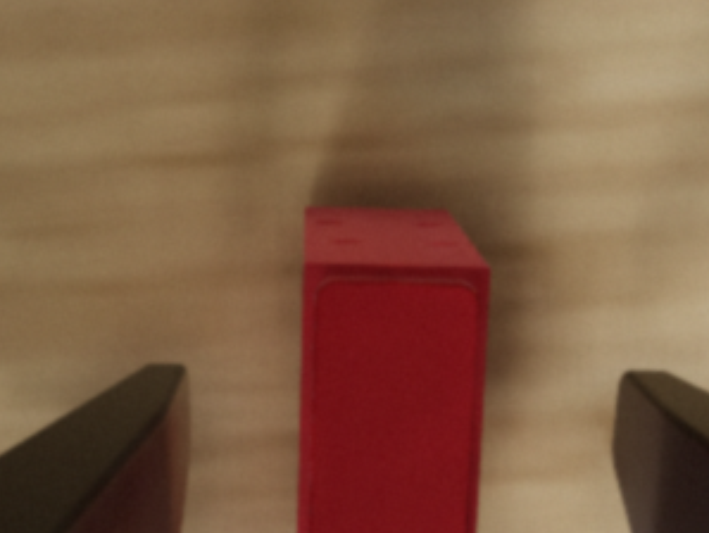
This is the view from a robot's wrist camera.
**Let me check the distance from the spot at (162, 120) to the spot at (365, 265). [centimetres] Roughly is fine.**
4cm

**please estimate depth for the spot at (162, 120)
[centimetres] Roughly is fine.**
12cm

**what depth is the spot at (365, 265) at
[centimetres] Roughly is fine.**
9cm

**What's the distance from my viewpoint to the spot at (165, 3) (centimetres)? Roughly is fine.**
11cm

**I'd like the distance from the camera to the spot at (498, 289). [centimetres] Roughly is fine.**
12cm

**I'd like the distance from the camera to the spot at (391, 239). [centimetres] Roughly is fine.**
10cm

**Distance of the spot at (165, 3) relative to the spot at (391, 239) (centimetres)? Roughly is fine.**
4cm

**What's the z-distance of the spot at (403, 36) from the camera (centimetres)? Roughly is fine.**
12cm

